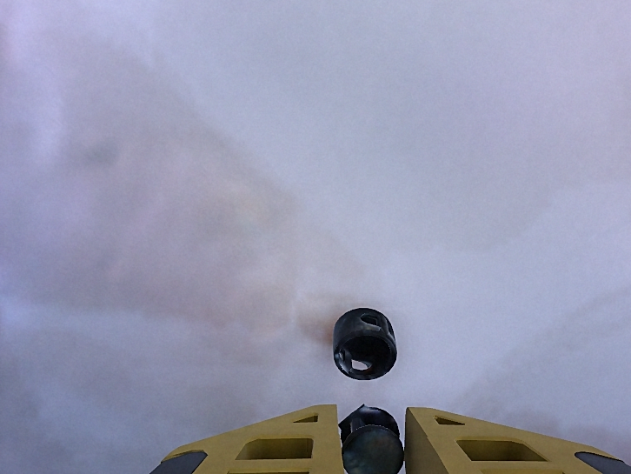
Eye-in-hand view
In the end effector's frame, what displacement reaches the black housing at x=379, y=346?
0.5 cm to the right, 0.9 cm up, 2.5 cm forward
